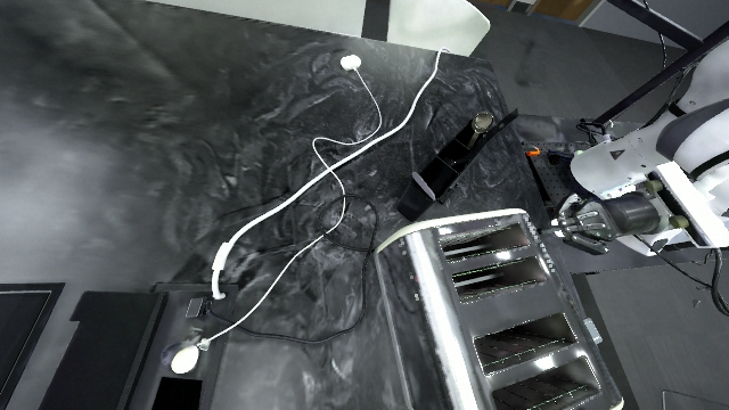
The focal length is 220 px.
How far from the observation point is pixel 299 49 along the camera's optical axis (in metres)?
0.663

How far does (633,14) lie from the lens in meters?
0.680

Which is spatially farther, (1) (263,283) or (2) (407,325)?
(1) (263,283)

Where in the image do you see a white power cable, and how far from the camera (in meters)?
(224, 246), 0.371 meters

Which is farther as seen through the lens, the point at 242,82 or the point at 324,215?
the point at 242,82

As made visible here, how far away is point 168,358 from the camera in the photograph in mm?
339

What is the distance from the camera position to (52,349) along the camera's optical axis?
0.313 metres

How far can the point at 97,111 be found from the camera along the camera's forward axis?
0.473 metres

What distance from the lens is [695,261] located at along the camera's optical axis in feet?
2.288

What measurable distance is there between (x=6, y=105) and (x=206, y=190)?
0.451 metres

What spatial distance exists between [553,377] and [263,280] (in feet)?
1.533

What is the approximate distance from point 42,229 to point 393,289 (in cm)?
60.6

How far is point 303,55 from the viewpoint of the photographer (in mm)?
656

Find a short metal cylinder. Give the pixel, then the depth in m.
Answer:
(482, 122), 0.492 m

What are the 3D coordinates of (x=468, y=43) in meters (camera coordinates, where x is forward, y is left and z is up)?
(1.046, -0.505, 0.781)

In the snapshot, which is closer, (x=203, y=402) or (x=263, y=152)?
(x=203, y=402)

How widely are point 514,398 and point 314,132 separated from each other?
598mm

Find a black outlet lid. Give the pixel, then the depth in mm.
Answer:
(114, 352), 303 mm

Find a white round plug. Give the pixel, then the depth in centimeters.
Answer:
(181, 359), 33.0 centimeters

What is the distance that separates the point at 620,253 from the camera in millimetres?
659

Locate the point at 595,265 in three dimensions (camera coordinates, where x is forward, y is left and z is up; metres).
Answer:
(0.625, -0.667, -0.176)
